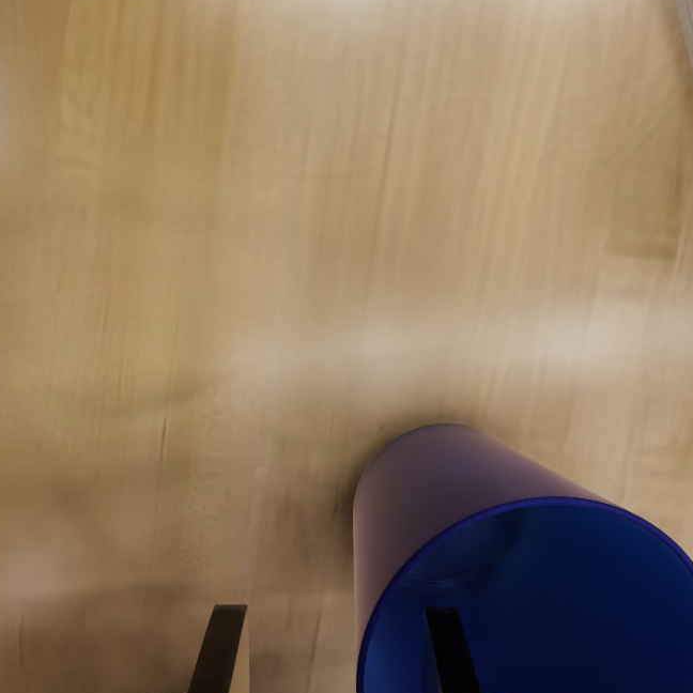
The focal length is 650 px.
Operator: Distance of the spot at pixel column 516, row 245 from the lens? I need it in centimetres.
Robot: roughly 22.6 cm
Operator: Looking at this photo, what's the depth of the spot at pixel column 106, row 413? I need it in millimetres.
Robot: roughly 221 mm
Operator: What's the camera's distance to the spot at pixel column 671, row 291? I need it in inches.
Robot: roughly 9.2 in
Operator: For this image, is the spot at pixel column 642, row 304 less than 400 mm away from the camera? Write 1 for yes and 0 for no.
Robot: 1
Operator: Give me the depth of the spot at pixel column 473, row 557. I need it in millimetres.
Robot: roughly 237 mm
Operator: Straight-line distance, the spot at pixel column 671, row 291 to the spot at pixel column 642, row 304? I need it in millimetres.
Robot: roughly 11 mm
